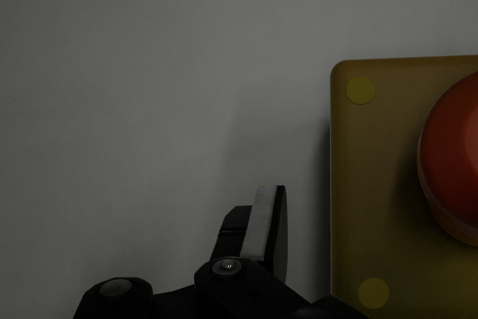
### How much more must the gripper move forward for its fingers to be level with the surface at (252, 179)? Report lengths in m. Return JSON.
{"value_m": 0.049}

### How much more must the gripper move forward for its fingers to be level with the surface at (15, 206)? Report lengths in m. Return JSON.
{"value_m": 0.043}

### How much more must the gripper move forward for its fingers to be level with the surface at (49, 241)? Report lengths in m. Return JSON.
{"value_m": 0.037}

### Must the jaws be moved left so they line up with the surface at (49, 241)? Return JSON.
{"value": true}

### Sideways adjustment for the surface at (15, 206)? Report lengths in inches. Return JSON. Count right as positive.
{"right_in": -5.5}

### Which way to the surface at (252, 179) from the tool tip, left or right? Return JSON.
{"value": "left"}

